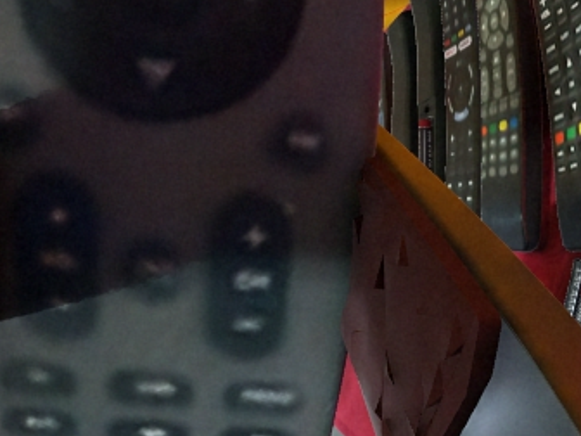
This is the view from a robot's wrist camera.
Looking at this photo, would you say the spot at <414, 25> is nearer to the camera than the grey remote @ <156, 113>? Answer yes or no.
No
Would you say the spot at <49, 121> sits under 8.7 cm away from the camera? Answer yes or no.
Yes
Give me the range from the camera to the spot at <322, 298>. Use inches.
2.6 in
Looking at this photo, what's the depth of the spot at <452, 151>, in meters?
0.366 m
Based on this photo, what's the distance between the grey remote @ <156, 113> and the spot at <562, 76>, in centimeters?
23.7 cm
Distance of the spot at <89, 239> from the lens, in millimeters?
60 mm
